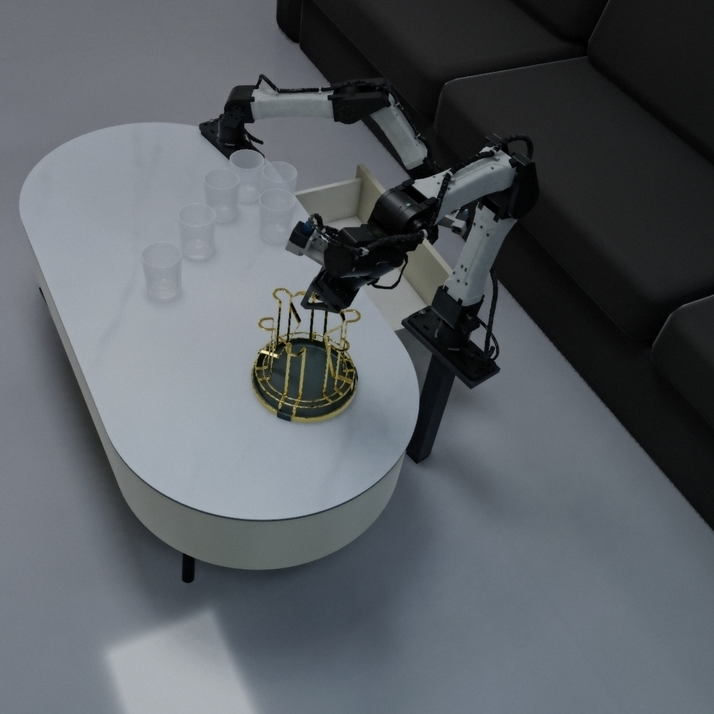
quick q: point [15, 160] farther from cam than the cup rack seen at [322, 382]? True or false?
True.
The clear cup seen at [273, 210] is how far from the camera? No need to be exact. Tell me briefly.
From the viewpoint of this photo, the clear cup seen at [273, 210] is 1.7 m away.
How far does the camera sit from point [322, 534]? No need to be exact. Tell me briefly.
The camera sees point [322, 534] at a depth of 1.5 m.
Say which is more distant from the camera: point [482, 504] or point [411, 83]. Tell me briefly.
In this photo, of point [482, 504] and point [411, 83], the more distant one is point [411, 83].
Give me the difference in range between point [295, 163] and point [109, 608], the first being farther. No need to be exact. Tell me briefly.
The depth gap between point [109, 608] and the farther point [295, 163] is 1.1 m.
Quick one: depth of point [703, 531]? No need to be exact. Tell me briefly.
The z-distance from the camera to point [703, 531] is 1.9 m.
